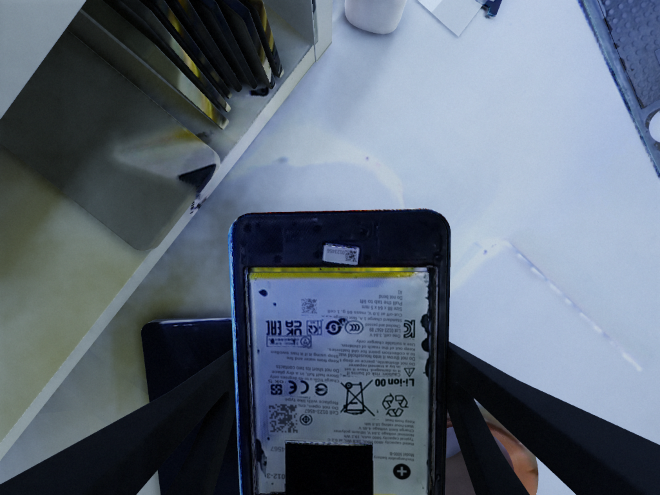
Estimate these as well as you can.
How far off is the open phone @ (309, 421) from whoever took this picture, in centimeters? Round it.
10

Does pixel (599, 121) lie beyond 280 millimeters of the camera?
Nope

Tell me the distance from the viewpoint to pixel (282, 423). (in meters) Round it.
0.10

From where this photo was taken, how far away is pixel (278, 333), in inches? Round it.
4

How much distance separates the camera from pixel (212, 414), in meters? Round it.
0.09

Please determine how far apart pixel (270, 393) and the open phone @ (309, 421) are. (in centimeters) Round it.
2

